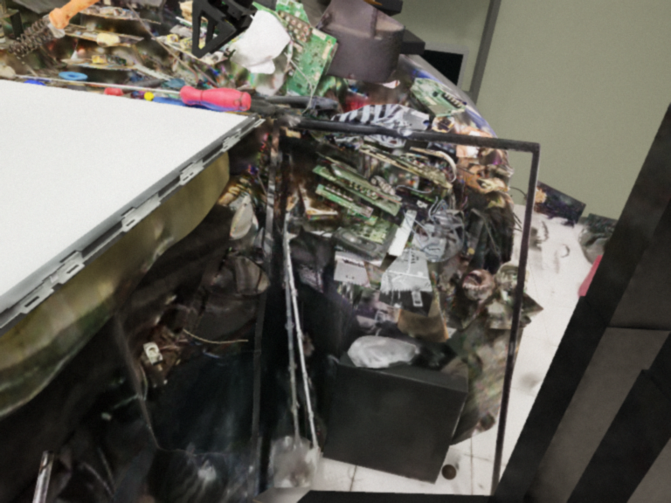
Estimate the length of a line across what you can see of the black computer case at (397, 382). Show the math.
Real size: about 30.9 cm
Endpoints: (336, 372), (467, 394)
Apparent size = sqrt((467 - 336)^2 + (394 - 372)^2) = 133 px
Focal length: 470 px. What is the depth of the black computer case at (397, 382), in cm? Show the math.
Distance = focal length * real size / apparent size = 470 * 30.9 / 133 = 109.2 cm
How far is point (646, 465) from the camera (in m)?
0.34
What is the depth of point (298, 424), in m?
1.15
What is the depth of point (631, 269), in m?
0.37
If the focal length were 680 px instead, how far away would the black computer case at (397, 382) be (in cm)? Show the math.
Distance = focal length * real size / apparent size = 680 * 30.9 / 133 = 158.0 cm
